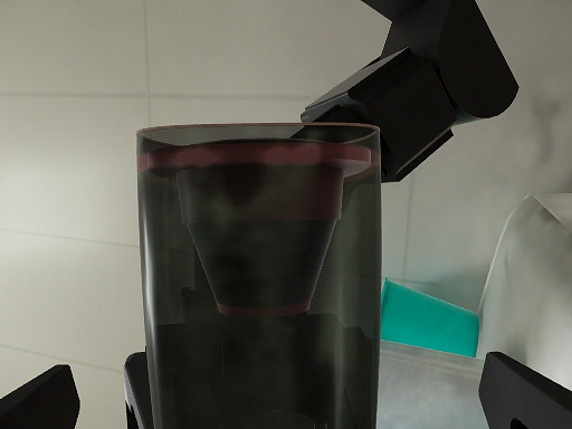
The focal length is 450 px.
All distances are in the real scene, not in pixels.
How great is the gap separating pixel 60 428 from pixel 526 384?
100 mm

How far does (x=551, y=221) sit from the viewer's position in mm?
524

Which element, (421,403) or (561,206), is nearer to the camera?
(421,403)

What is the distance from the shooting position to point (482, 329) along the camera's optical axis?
646 millimetres

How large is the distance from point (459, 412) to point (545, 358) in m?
0.092

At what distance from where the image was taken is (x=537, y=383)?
0.088m

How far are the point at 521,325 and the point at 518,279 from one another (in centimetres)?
6.8

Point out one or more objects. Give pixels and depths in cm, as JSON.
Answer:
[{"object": "handheld vacuum cleaner", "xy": [291, 331], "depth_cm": 13.3}]

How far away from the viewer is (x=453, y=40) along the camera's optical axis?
1.227 feet

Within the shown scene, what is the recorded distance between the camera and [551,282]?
0.422 meters

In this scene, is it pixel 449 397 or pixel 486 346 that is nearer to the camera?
pixel 449 397

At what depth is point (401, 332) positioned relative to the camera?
2.164 feet

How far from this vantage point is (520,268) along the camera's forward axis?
1.737ft

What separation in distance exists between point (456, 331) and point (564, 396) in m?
0.623

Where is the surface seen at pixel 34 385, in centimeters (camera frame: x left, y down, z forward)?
(5.2, 3.6, 9.3)

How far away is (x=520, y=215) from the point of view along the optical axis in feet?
2.045

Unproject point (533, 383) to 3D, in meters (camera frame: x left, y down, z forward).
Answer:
(-0.049, 0.033, 0.088)

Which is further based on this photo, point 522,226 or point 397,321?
point 397,321
